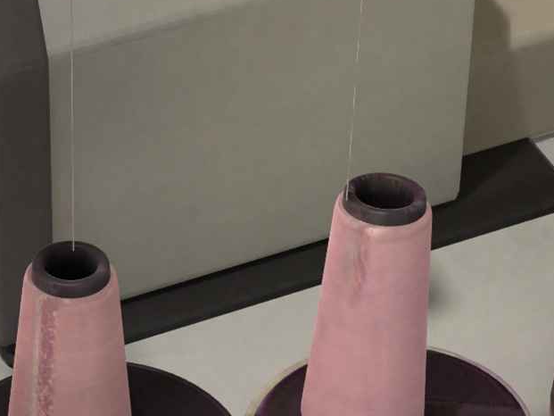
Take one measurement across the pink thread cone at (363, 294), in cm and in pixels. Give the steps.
Real span ≈ 4.2 cm
Edge pixels: (320, 293), (428, 297)
Apparent span = √((428 − 320)² + (297 − 293)²) = 108 px
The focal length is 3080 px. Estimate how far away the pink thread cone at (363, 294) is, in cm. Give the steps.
Depth = focal length × real span / apparent span = 3080 × 4.2 / 108 = 119.8 cm
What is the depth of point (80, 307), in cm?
113.2
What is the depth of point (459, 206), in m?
1.520
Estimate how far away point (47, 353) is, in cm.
114.2
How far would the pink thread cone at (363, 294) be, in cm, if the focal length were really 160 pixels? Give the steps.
Depth = focal length × real span / apparent span = 160 × 4.2 / 108 = 6.2 cm
